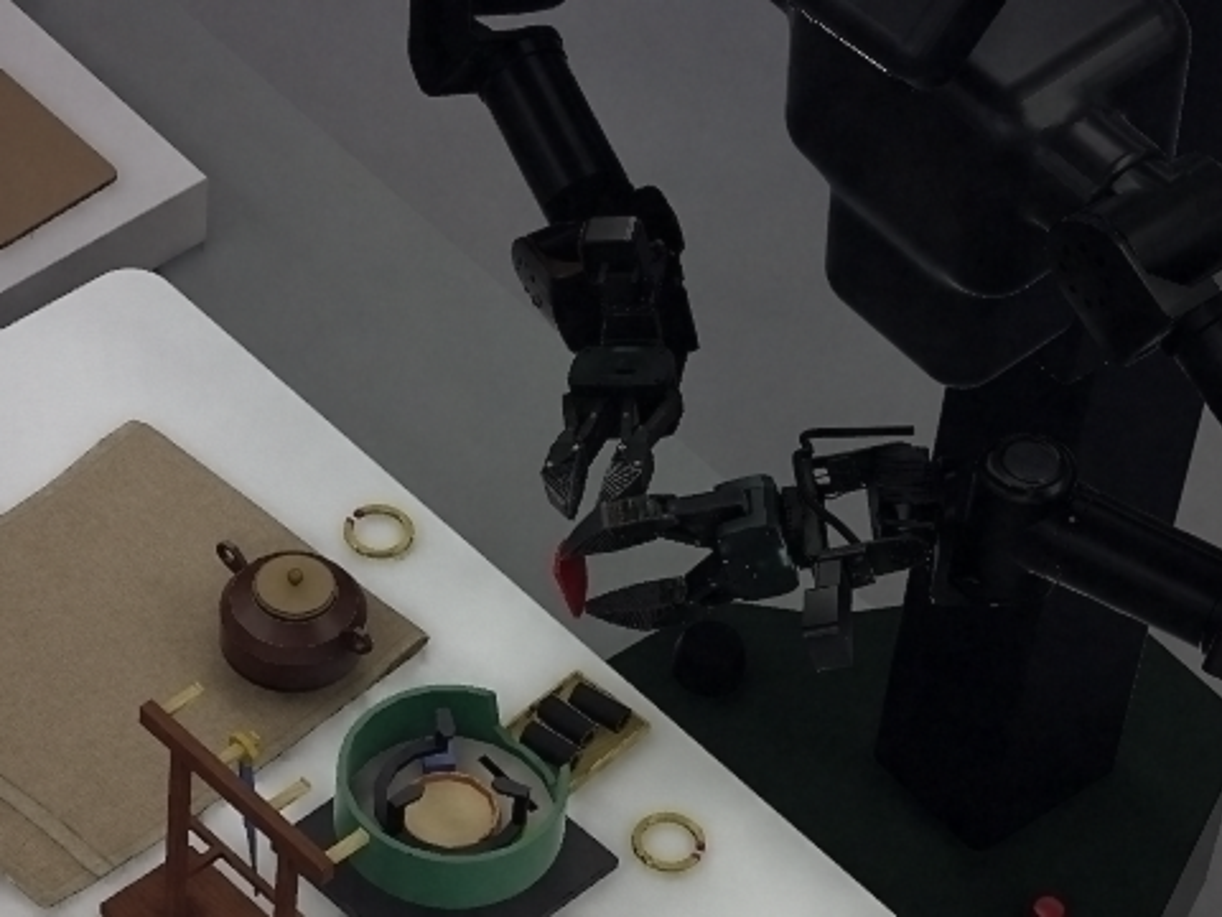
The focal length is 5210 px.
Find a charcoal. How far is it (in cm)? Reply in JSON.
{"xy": [571, 717], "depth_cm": 408.6}
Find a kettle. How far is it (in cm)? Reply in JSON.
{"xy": [286, 625], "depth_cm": 405.5}
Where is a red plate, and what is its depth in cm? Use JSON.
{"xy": [568, 574], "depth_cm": 387.9}
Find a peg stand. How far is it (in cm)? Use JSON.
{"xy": [176, 885], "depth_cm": 388.3}
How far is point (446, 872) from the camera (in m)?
3.88
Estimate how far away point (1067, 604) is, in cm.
447.5
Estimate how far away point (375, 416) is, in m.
5.40
